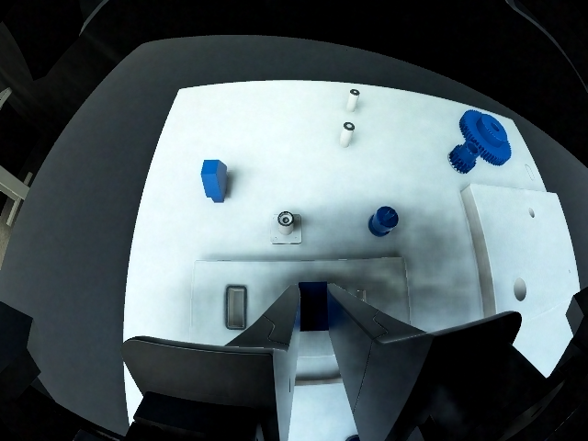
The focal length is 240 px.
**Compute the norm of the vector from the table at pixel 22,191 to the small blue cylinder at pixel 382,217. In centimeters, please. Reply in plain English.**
About 142.1cm.

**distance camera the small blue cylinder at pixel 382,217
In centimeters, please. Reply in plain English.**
Roughly 13.0cm from the viewpoint.

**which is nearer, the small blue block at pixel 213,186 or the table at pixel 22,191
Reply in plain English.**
The small blue block is closer.

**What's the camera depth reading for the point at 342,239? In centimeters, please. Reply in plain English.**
That's 13.9cm.

